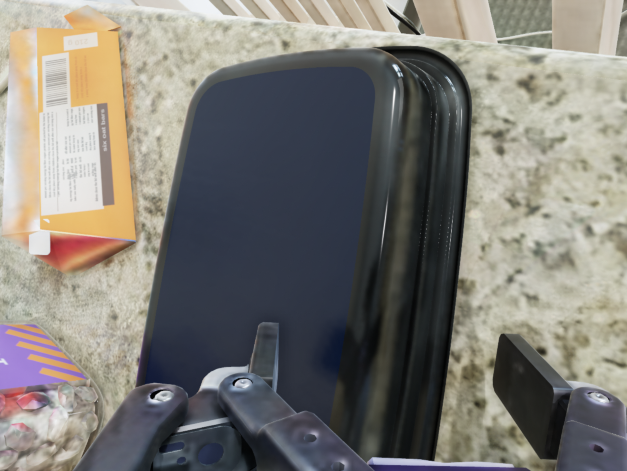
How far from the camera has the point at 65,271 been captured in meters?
0.317

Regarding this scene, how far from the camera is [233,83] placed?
0.708 feet

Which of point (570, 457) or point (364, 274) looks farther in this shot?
point (364, 274)

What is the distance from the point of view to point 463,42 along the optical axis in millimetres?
210

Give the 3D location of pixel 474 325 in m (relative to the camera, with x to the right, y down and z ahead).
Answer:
(0.065, 0.036, 0.185)

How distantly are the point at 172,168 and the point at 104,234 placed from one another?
2.40 inches

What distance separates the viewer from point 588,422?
0.340 feet

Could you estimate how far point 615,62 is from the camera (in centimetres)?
17.6

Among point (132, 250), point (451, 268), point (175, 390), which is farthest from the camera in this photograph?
point (132, 250)

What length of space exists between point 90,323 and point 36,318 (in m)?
0.066

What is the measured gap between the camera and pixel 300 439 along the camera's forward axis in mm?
87

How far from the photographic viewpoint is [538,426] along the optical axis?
130 mm

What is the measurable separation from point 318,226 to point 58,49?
0.262 m

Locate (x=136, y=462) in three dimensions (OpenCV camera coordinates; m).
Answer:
(-0.033, 0.042, 0.085)

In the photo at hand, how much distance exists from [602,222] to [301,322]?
0.117 metres

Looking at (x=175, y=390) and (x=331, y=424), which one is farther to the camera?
(x=331, y=424)

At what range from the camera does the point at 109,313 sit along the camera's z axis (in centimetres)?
30.0
